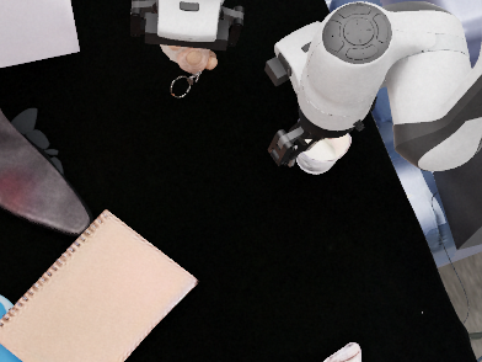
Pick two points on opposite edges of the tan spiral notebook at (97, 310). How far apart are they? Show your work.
Physical size ≈ 14.5 cm
Edge pixels: (50, 268), (136, 346)
Size in pixels = √((136 - 50)² + (346 - 268)²) = 116 px
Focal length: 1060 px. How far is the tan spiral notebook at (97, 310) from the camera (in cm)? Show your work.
Distance = focal length · physical size / size in pixels = 1060 · 14.5 / 116 = 132.5 cm
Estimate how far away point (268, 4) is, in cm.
152.1
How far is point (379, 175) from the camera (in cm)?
146.1
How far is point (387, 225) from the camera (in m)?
1.438
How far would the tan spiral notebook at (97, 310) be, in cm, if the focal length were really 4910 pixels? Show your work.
Distance = focal length · physical size / size in pixels = 4910 · 14.5 / 116 = 613.8 cm
